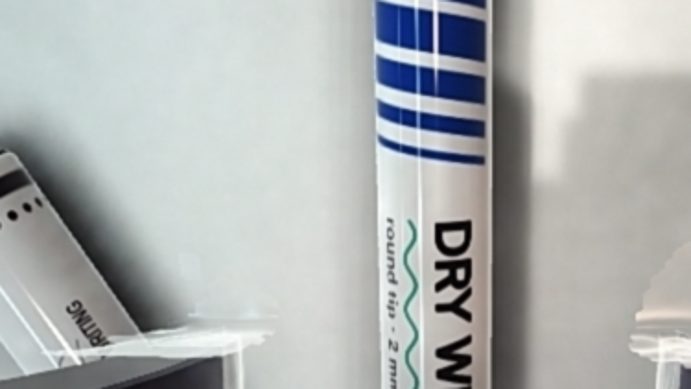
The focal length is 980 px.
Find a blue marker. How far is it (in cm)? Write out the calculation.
Position in the image: (433, 0)
Edges: (379, 302), (489, 302)
Apparent size = 489 − 379 = 110 px
True size ≈ 1.4 cm
Depth = focal length × true size ÷ apparent size = 980 × 1.4 ÷ 110 = 12.5 cm
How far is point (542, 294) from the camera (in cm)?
14.1
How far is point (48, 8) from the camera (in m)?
0.130
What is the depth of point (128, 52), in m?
0.132
